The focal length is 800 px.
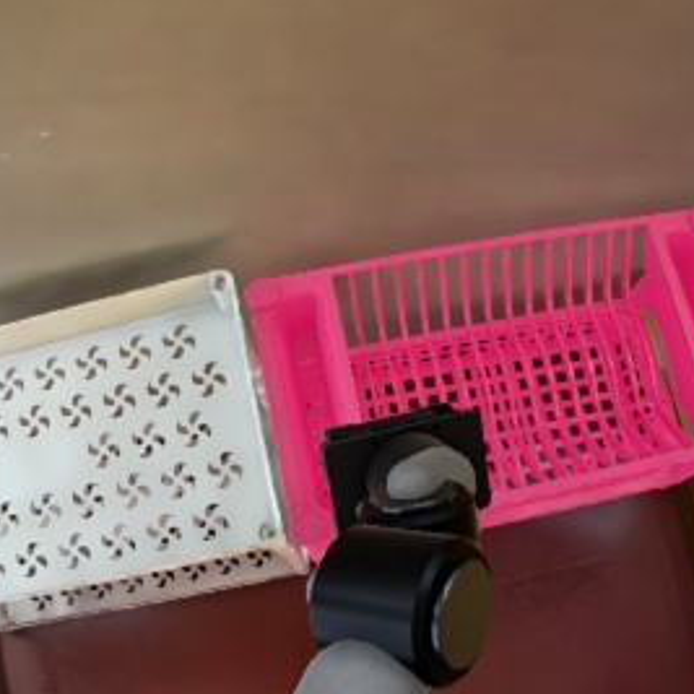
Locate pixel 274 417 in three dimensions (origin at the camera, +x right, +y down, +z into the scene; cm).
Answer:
(-5.8, 5.6, 64.2)

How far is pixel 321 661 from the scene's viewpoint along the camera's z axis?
0.977ft

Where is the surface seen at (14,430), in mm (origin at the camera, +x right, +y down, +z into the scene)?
(-272, 63, 617)

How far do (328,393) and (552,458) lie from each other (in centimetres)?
20.2

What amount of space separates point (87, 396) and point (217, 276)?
14.4 centimetres

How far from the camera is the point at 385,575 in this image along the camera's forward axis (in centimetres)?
30.2

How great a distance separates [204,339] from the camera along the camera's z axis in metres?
0.639

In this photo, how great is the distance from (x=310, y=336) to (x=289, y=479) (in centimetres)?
15.2

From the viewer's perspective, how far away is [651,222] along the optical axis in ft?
2.291

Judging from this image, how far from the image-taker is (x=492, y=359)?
3.069ft

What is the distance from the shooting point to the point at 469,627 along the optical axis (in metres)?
0.308

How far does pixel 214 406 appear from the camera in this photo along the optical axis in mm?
621

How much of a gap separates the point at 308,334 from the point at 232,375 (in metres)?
0.117

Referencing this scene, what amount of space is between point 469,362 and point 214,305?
1.259 ft

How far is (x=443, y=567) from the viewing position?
300mm

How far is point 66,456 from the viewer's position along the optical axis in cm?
61.0

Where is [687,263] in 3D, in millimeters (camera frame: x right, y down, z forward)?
(328, -86, 730)
